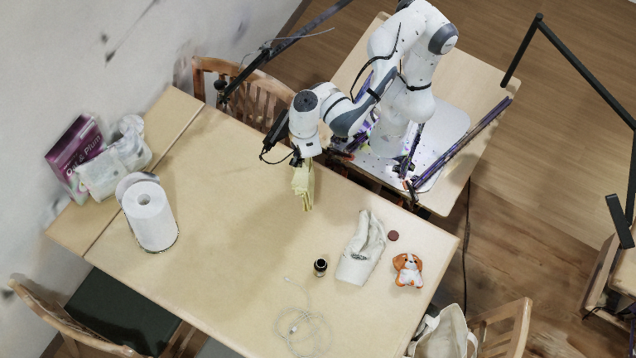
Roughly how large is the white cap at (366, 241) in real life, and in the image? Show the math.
True span ≈ 25.7 cm
Edges: (349, 282), (377, 218)
Span in pixels = √((377 − 349)² + (282 − 218)²) = 70 px
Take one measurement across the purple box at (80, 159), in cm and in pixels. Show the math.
True span ≈ 21.4 cm
Edges: (61, 183), (102, 135)
Span in pixels = √((102 − 61)² + (183 − 135)²) = 63 px
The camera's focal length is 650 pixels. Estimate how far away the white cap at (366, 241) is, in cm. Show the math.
Distance from the camera = focal length × true span ÷ span in pixels = 650 × 25.7 ÷ 70 = 238.6 cm
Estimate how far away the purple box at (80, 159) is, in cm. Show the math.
Distance from the camera = focal length × true span ÷ span in pixels = 650 × 21.4 ÷ 63 = 220.8 cm
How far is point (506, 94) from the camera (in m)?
2.773
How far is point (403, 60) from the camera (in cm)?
215.9
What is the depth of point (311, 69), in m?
3.665
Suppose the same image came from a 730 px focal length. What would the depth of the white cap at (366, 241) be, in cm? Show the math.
Distance from the camera = focal length × true span ÷ span in pixels = 730 × 25.7 ÷ 70 = 268.0 cm
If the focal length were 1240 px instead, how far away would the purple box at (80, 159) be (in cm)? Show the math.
Distance from the camera = focal length × true span ÷ span in pixels = 1240 × 21.4 ÷ 63 = 421.2 cm
